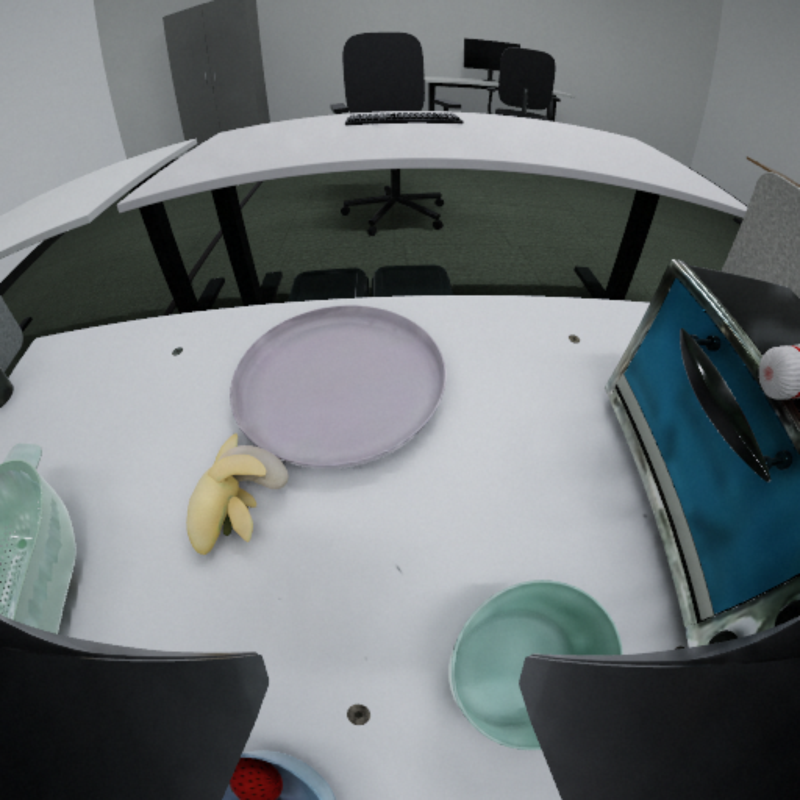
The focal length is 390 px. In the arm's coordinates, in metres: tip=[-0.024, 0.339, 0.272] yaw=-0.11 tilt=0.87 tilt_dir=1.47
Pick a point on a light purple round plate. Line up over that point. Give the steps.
Light purple round plate: pixel (316, 369)
Spot straight below the gripper: (401, 678)
Offset right in the image ≈ -0.109 m
Offset up in the image ≈ 0.355 m
Image right, in the arm's axes = (cos(yaw), sin(yaw)) = (cos(-0.11), sin(-0.11)) = (0.994, -0.110)
Image up, in the arm's axes = (-sin(yaw), cos(yaw)) = (0.110, 0.994)
Move = offset right * image right + offset up * image up = -0.109 * (0.994, -0.110) + 0.355 * (0.110, 0.994) = (-0.069, 0.365) m
Goal = tip + move = (-0.024, 0.339) + (-0.069, 0.365) = (-0.093, 0.704) m
Distance to move = sqrt((-0.069)^2 + 0.365^2) = 0.371 m
Lined up before the move (within 0.02 m)? 0.371 >= 0.02, so no
